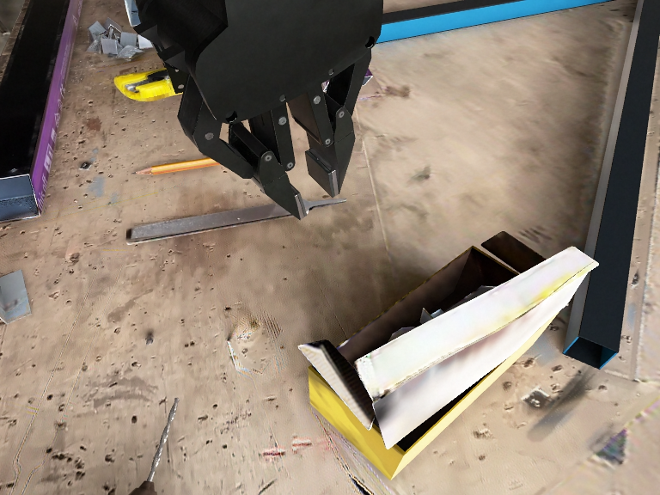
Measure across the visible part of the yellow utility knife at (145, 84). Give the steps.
True span: about 3.1 cm
Opposite edges: (143, 72), (148, 101)
Span in pixels = sqrt((148 - 143)^2 + (101 - 72)^2) = 29 px
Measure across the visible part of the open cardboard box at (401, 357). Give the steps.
True span: about 16.4 cm
Opposite edges: (332, 424), (522, 243)
Span in pixels = sqrt((522 - 332)^2 + (424 - 243)^2) = 262 px
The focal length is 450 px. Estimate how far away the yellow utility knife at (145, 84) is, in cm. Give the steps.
Depth = focal length * true span / span in pixels = 450 * 3.1 / 29 = 48.1 cm
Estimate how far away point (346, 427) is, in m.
0.265
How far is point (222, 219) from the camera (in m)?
0.389
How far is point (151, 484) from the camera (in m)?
0.232
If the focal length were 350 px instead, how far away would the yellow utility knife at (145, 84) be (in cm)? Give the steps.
Depth = focal length * true span / span in pixels = 350 * 3.1 / 29 = 37.4 cm
